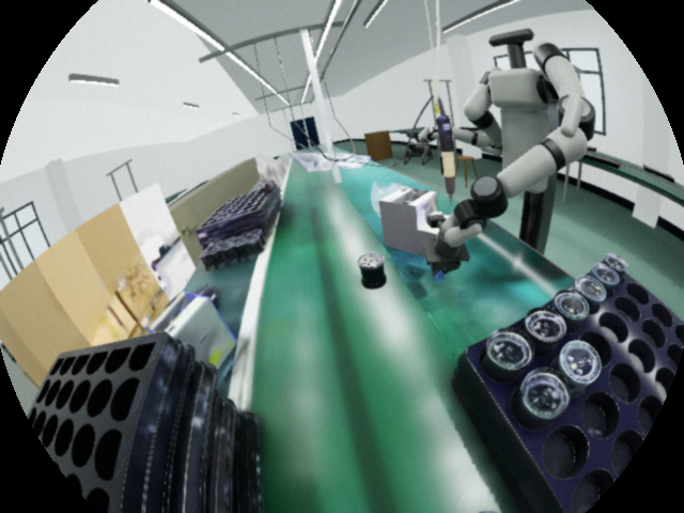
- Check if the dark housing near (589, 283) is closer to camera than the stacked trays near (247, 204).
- Yes
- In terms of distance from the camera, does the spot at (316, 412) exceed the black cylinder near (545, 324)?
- Yes
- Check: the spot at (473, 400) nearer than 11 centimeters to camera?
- No
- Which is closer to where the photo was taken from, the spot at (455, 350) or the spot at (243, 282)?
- The spot at (455, 350)
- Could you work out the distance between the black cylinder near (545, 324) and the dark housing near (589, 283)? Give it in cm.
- 17.0 centimeters
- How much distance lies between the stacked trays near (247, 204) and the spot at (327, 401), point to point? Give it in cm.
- 107.7 centimeters
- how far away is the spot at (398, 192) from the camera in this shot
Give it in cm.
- 77.5 centimeters
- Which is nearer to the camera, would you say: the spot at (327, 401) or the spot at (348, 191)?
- The spot at (327, 401)
